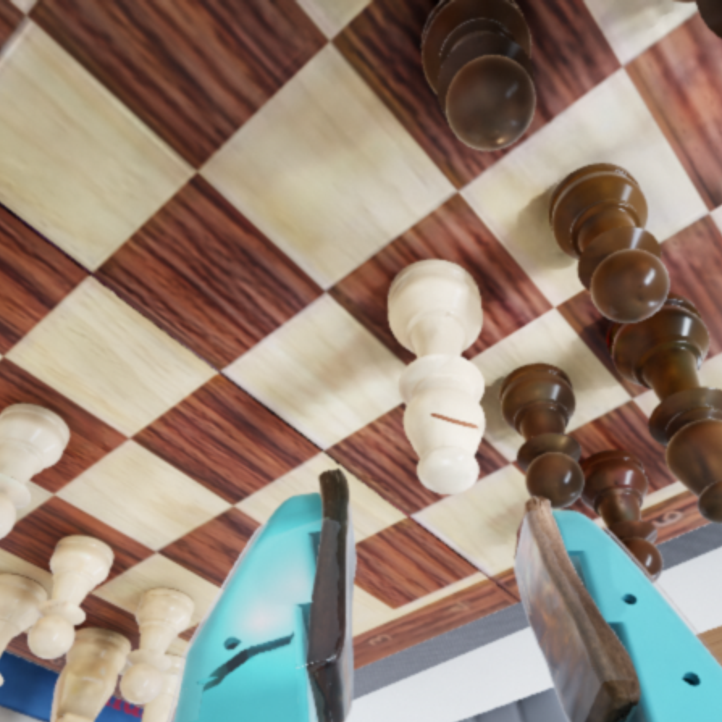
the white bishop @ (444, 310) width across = 0.5 inches
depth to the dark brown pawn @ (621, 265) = 3.7 inches
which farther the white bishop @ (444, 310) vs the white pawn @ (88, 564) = the white pawn
